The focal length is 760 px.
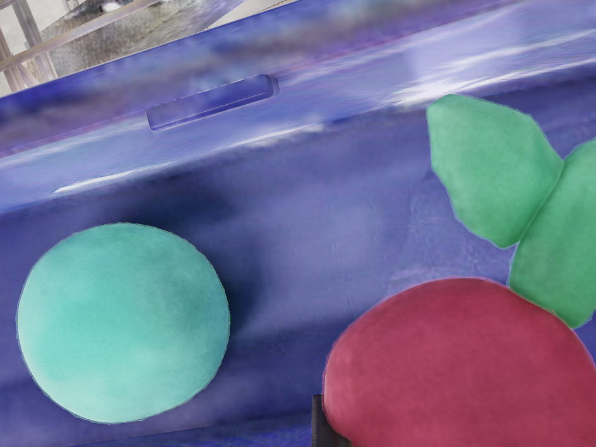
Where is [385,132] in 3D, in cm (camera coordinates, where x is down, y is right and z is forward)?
(-3.0, 2.9, 24.9)

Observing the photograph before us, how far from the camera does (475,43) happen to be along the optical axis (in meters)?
0.148

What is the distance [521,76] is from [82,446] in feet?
0.698

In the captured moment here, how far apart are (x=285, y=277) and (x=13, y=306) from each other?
110 mm

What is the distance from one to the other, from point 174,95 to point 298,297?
14.7 cm

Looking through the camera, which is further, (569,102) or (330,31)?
(569,102)

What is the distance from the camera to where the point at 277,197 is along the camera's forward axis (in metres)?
0.262

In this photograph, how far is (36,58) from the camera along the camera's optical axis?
29.9cm

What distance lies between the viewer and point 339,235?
0.259m

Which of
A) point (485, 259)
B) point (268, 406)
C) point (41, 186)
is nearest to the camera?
point (41, 186)

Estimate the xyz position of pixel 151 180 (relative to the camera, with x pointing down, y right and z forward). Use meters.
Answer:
(-0.015, -0.052, 0.271)

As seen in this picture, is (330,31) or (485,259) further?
(485,259)

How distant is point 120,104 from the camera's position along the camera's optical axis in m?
0.132

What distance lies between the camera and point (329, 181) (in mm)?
257

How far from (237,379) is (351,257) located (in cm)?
6.4

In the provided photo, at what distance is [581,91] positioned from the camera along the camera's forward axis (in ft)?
0.764

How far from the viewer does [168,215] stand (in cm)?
27.2

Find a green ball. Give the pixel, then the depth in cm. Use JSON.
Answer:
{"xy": [134, 317], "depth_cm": 22.5}
